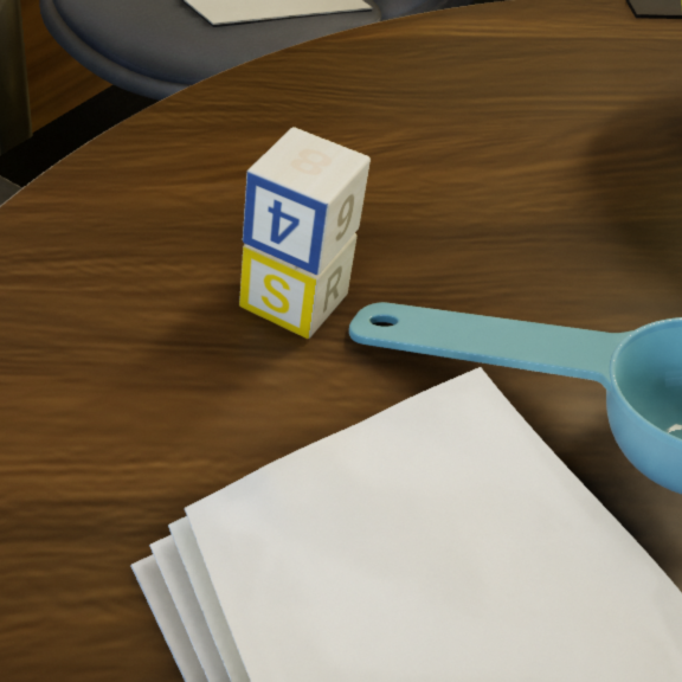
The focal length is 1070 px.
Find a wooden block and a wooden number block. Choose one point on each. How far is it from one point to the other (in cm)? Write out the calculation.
Wooden block: at (278, 298), depth ≈ 36.6 cm
Wooden number block: at (284, 210), depth ≈ 34.0 cm
Difference across the image ≈ 2.7 cm
Depth difference = 36.6 - 34.0 = 2.6 cm
Total distance = √(difference across the image² + depth difference²) = √(2.7² + 2.6²) = 3.7 cm
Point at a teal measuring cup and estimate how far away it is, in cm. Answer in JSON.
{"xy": [657, 438], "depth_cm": 30.5}
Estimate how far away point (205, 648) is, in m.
0.281
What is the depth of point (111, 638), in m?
0.290
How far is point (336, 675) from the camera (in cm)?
26.8
